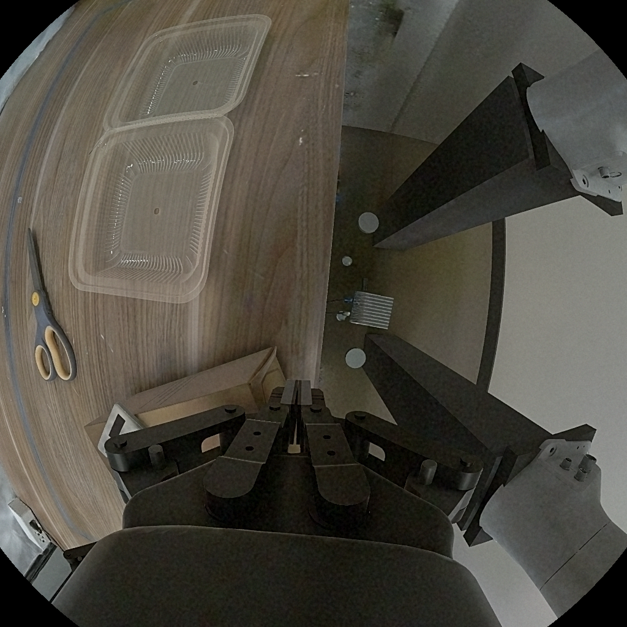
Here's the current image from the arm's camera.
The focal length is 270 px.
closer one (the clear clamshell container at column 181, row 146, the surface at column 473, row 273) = the clear clamshell container at column 181, row 146
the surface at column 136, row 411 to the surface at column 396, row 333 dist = 107 centimeters
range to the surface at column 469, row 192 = 36 centimeters
